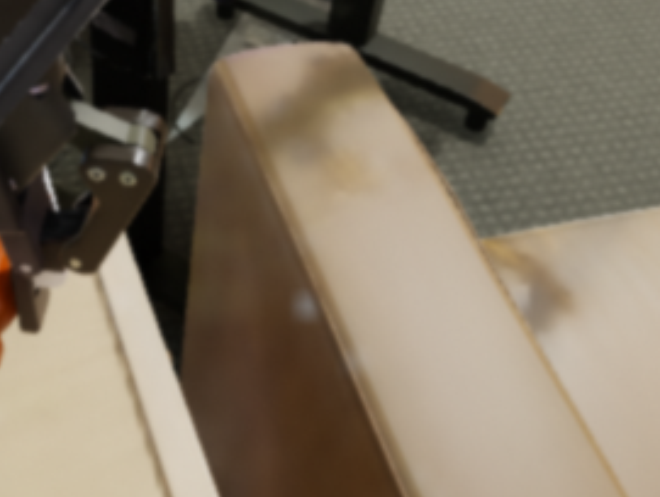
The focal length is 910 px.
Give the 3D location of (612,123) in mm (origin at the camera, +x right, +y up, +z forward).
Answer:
(505, 230, 1769)

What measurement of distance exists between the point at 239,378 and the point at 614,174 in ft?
3.815

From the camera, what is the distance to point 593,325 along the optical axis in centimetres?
82.4

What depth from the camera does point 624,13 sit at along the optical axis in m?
2.022

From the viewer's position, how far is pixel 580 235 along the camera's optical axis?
0.906 meters

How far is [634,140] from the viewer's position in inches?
68.71

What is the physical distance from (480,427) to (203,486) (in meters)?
0.151

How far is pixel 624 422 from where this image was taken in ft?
2.520

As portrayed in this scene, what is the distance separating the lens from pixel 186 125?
158.5 centimetres

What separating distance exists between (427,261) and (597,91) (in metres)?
1.420

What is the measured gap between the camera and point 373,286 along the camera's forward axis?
0.497 meters

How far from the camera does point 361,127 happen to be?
0.577 m

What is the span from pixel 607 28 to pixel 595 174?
461mm

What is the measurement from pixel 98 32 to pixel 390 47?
803 mm

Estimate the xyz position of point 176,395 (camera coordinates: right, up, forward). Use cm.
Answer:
(-6.6, -6.3, 38.6)

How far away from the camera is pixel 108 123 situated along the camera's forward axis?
0.903 feet

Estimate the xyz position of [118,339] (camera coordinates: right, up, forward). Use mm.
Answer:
(-96, -42, 405)

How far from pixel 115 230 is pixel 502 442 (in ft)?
0.781
